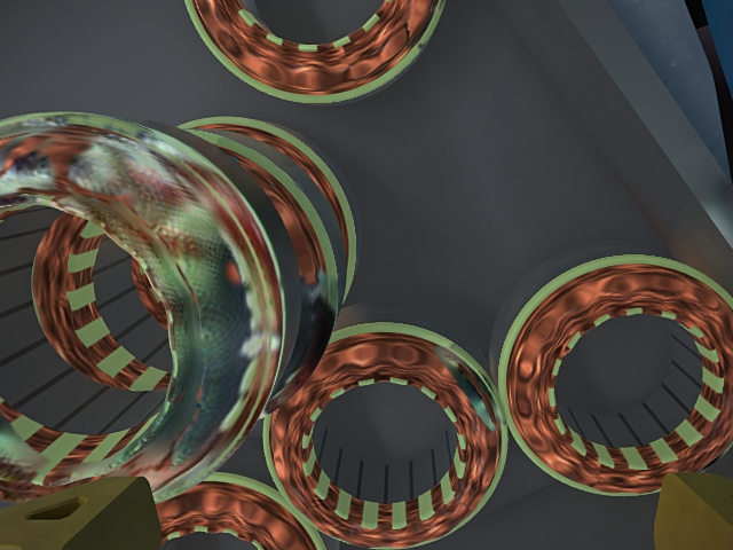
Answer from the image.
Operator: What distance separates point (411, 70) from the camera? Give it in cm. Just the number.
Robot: 33
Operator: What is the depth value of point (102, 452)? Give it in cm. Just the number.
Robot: 18
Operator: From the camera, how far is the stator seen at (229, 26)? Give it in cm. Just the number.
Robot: 27
